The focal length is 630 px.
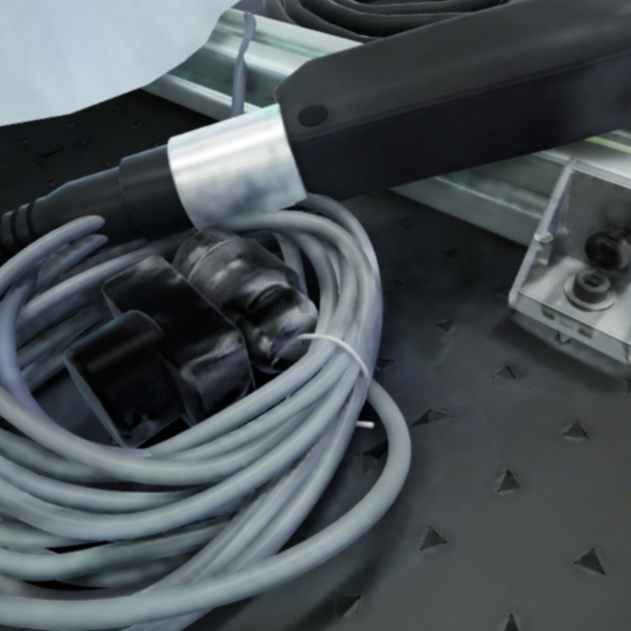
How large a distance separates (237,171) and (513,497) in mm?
116

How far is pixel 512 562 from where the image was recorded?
0.145 m

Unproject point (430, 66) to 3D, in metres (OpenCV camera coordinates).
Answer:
(0.033, -0.072, 0.180)

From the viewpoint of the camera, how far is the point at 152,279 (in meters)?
0.179

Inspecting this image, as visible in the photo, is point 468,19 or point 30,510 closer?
point 30,510

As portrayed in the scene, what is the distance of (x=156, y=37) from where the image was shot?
0.724 feet

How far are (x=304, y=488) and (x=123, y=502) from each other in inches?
1.67

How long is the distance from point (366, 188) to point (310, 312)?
0.046 meters

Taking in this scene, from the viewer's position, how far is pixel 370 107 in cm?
17.5

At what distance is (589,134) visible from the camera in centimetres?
18.6

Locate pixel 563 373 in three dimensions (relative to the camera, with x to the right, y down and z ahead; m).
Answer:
(0.072, 0.017, 0.182)

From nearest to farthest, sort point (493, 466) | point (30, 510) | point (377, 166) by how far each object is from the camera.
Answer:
1. point (30, 510)
2. point (493, 466)
3. point (377, 166)

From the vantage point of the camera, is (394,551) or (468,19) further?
(468,19)

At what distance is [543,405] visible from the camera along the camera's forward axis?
0.175m

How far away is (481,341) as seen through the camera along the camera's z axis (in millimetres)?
194

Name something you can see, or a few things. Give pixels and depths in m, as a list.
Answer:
- coiled gray cable (215, 555): 0.141 m

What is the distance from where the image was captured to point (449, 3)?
359 millimetres

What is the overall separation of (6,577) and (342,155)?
0.454 ft
